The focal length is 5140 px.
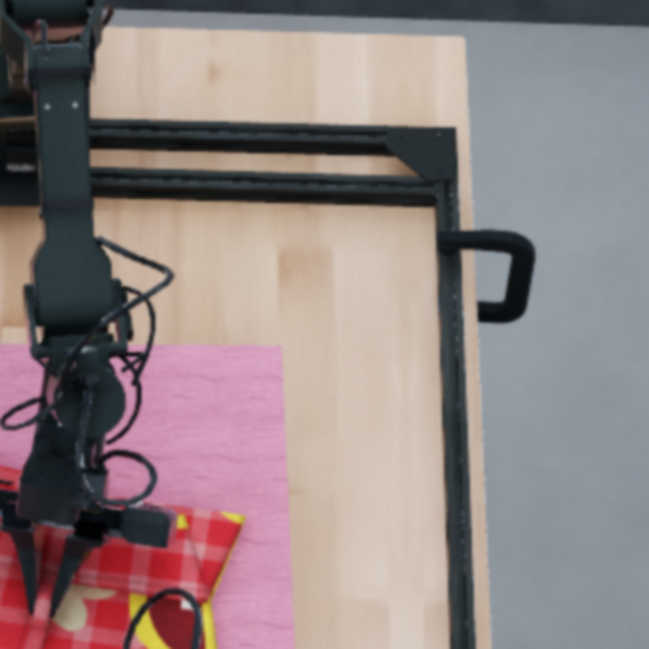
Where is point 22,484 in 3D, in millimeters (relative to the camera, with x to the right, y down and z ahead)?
(-235, 125, 4001)

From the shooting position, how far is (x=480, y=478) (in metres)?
4.329

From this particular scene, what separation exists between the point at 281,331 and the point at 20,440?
0.307 m

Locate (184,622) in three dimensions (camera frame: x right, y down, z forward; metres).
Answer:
(-0.112, 0.238, 4.104)

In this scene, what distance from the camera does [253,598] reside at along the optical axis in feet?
13.540

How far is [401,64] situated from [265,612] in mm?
662

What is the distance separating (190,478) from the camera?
13.746 feet

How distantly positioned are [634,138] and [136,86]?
1242 millimetres

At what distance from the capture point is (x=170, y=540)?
4.066 meters

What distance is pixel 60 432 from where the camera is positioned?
4051 millimetres

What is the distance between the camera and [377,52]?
4.587 metres

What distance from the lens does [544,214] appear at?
18.411 ft

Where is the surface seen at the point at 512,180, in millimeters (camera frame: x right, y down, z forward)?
(206, -158, 5635)

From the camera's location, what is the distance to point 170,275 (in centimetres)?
398.3

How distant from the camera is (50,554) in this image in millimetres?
4114
